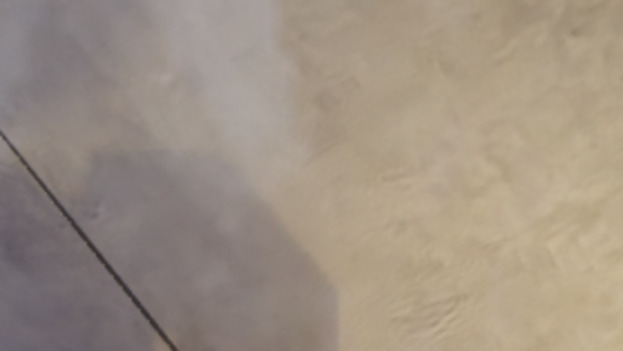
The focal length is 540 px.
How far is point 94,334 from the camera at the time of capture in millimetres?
101

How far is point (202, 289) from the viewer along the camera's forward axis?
0.327ft

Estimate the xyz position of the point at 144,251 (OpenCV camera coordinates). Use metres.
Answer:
(-0.031, 0.014, 0.097)

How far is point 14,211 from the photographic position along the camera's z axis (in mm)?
94

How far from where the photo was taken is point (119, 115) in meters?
0.090

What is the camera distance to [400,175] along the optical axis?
9.5 centimetres

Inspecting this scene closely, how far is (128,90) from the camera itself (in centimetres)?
8.9

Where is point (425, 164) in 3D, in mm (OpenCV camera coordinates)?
(19, -1, 95)

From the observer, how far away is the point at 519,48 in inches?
3.55

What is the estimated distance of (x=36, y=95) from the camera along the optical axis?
89 mm

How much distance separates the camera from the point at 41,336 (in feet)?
0.331
